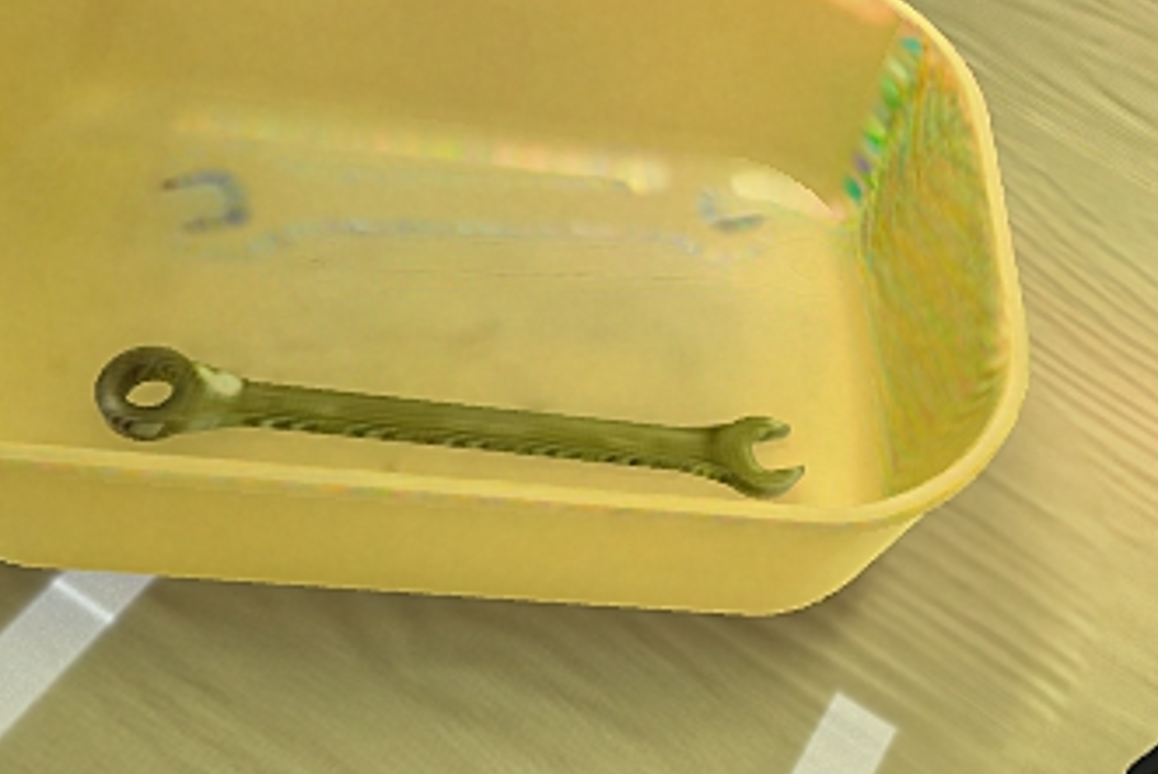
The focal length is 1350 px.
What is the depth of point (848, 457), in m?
0.340
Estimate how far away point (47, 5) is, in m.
0.329
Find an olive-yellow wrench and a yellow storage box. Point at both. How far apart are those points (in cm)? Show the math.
Olive-yellow wrench: pixel (701, 457), depth: about 32.8 cm
Yellow storage box: pixel (327, 117), depth: about 36.7 cm
Difference in the image plane: about 13.6 cm
Depth difference = 36.7 - 32.8 = 3.9 cm
Total distance = sqrt(difference in the image plane^2 + depth difference^2) = sqrt(13.6^2 + 3.9^2) = 14.1 cm
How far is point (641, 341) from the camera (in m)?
0.349
